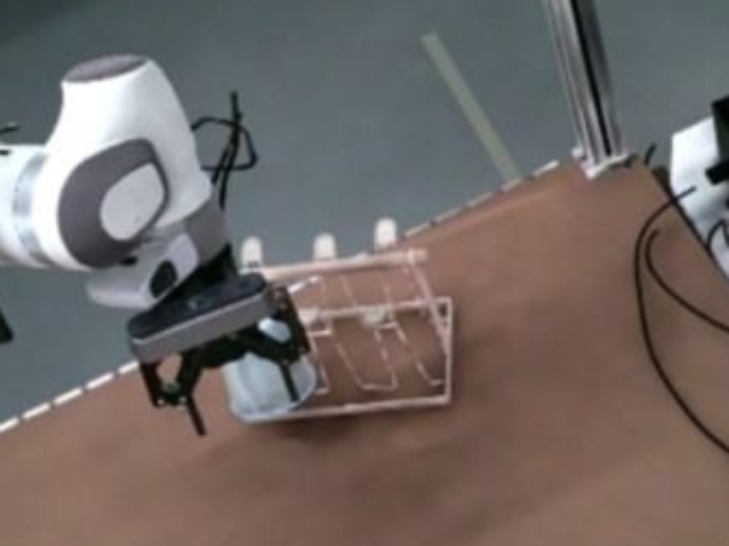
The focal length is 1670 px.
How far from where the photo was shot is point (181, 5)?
3343 millimetres

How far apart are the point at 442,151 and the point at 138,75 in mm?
1659

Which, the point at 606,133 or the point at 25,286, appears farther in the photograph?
the point at 25,286

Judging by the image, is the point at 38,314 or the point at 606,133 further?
the point at 38,314

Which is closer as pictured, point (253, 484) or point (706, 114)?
point (253, 484)

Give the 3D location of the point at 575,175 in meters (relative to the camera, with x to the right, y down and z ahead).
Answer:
(0.235, -0.109, 1.873)

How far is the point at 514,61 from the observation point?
9.878ft

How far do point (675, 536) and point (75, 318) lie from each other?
1.57 m

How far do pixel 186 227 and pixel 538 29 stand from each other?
179.8cm

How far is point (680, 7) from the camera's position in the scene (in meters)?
2.98

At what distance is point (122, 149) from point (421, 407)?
571mm

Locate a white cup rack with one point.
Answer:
(401,259)

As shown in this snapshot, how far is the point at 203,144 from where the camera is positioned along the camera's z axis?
309.3 centimetres

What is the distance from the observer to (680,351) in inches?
66.89

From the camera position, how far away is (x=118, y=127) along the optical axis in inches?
50.72

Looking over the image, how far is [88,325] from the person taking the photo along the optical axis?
2903 millimetres

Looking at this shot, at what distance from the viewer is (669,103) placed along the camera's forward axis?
2858mm

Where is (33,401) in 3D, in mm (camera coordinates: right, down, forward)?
(-561, 218, 2832)
